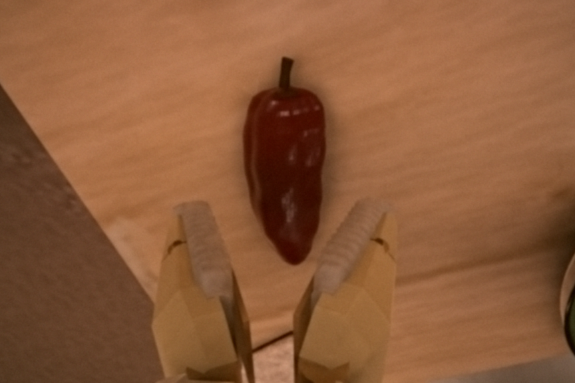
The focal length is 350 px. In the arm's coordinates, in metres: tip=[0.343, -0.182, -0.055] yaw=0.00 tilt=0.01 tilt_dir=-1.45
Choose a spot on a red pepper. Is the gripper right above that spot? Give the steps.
Red pepper: pixel (285, 112)
Spot straight below the gripper: (287, 187)
Error right in the picture ≈ 0.000 m
Error up in the picture ≈ 0.046 m
Picture right, in the arm's axes = (cos(yaw), sin(yaw)) = (cos(0.00), sin(0.00)) = (1.000, 0.000)
Picture up, in the arm's axes = (-sin(yaw), cos(yaw)) = (0.000, 1.000)
Move = error right * picture right + error up * picture up = 0.000 * (1.000, 0.000) + 0.046 * (0.000, 1.000) = (0.000, 0.046) m
Target = tip + move = (0.343, -0.182) + (0.000, 0.046) = (0.343, -0.136) m
Length of the move = sqrt(0.000^2 + 0.046^2) = 0.046 m
Lined up (within 0.02 m)? 0.046 >= 0.02, so no
